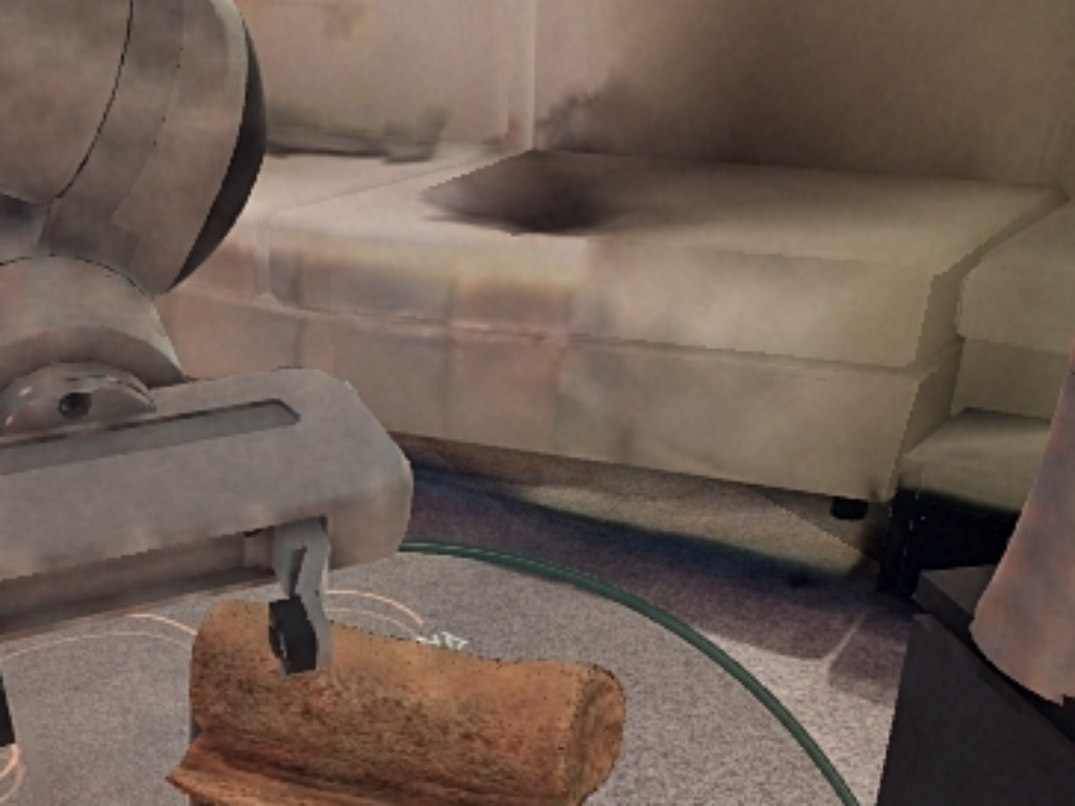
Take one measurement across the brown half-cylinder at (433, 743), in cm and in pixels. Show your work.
Physical size ≈ 18.7 cm
Edge pixels: (189, 698), (607, 775)
Size in pixels = sqrt((607 - 189)^2 + (775 - 698)^2) = 425 px
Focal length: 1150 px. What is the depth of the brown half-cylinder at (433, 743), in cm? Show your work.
Distance = focal length * physical size / size in pixels = 1150 * 18.7 / 425 = 50.6 cm
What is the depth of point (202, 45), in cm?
39.4
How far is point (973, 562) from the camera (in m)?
1.293
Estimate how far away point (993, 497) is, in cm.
125.3
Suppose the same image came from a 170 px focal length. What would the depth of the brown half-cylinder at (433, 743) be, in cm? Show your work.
Distance = focal length * physical size / size in pixels = 170 * 18.7 / 425 = 7.5 cm
